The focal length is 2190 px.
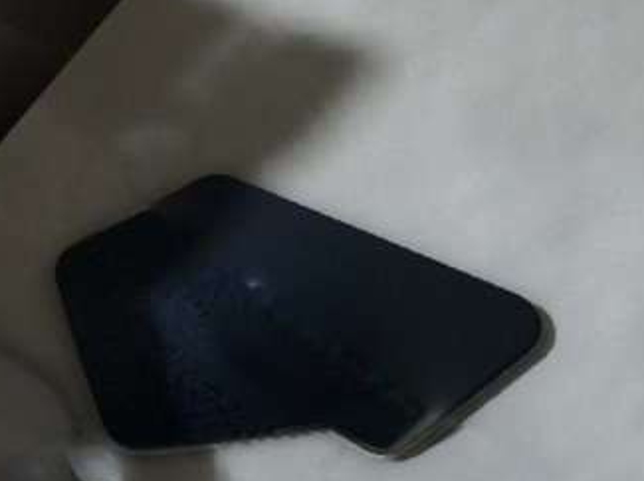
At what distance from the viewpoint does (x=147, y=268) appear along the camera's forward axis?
1.313 metres

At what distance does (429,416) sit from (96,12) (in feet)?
4.501

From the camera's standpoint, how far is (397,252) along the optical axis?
131.9cm

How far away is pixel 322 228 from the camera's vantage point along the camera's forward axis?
4.354 feet

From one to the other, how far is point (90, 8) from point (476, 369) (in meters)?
1.361

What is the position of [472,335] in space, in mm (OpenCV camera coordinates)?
(89, 56, 1291)

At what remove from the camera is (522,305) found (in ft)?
4.268

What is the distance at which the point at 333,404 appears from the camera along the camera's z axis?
1268 mm

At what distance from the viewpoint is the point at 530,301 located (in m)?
1.305

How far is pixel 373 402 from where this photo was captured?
1.269 metres

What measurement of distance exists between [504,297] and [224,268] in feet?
0.552

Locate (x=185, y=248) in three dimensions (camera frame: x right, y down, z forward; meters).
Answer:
(-0.082, 0.005, 1.320)

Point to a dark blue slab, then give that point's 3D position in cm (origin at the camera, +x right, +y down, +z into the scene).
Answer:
[224, 293], at (-5.8, 3.2, 130.4)

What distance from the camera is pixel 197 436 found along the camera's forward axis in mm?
1258

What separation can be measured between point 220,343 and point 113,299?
0.231 feet
